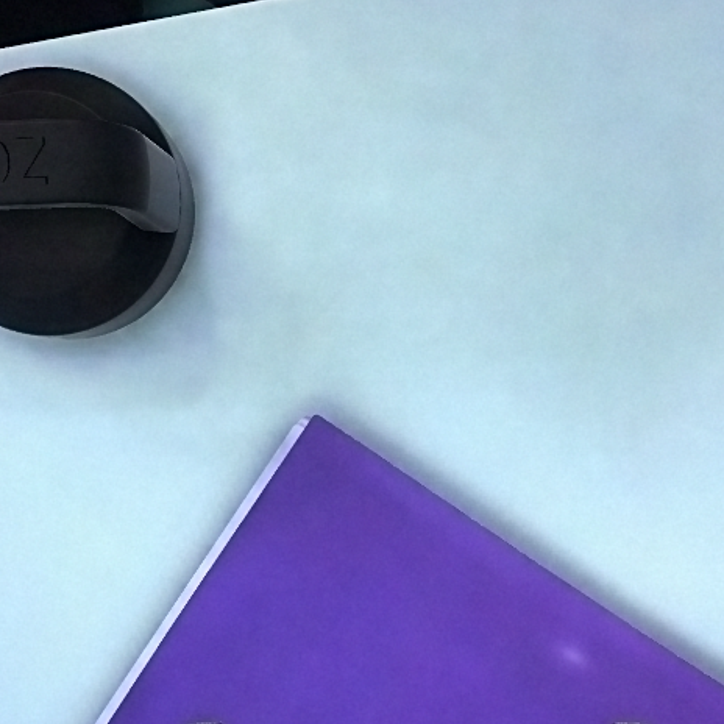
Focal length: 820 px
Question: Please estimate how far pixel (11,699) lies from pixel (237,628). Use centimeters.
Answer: 7.7

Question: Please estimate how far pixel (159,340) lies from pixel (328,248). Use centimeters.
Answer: 5.7

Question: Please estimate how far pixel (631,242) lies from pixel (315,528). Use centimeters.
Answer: 12.4

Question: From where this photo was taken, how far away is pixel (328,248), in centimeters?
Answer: 24.5

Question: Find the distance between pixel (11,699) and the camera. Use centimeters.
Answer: 24.8

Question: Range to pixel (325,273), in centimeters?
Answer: 24.5

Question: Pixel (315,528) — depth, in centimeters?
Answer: 23.2

